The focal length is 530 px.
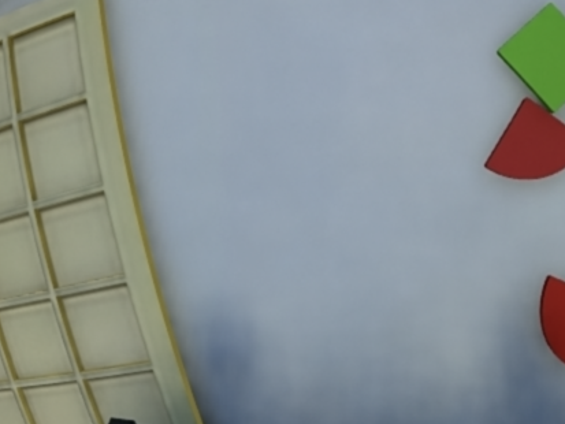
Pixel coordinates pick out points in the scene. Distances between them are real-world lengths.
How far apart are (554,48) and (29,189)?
0.571 feet

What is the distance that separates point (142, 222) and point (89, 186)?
20mm

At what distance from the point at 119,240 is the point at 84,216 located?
0.049ft

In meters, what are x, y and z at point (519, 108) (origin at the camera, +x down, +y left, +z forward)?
(-0.031, -0.072, 0.148)

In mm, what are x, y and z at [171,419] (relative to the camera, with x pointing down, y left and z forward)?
(68, 38, 164)

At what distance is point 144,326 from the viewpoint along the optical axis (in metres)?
0.162

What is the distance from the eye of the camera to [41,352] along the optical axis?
169 millimetres

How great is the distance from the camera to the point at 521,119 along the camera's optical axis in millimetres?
148

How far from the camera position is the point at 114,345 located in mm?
166

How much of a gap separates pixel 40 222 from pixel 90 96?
45mm

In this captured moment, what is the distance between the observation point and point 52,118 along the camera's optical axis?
16.1 cm

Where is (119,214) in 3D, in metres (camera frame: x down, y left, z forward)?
(0.001, 0.050, 0.160)

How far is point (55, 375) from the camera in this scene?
16.8 cm

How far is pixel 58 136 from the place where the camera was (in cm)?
16.2

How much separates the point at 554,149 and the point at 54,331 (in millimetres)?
174

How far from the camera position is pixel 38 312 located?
16.8 centimetres

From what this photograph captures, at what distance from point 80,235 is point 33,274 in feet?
0.077

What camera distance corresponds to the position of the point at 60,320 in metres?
0.165
